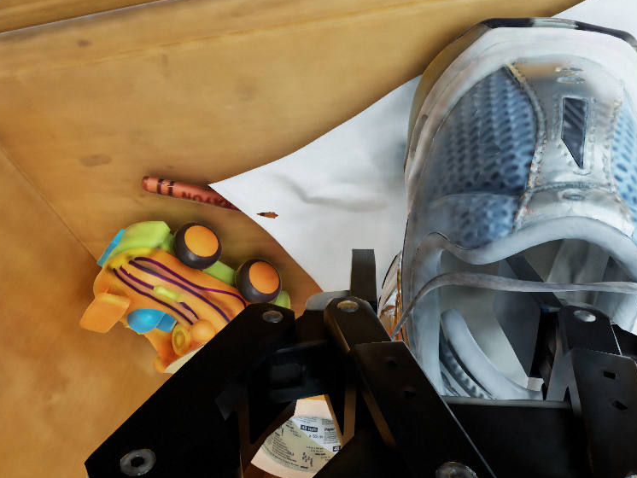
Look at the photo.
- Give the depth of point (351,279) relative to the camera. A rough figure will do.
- Around 14 cm
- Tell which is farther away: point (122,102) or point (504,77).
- Point (122,102)
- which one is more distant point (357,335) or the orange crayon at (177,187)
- The orange crayon at (177,187)
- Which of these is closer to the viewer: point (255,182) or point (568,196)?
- Point (568,196)
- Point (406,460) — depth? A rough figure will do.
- Around 8 cm
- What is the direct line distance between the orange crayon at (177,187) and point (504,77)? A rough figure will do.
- Around 18 cm
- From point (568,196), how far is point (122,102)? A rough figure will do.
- Around 21 cm
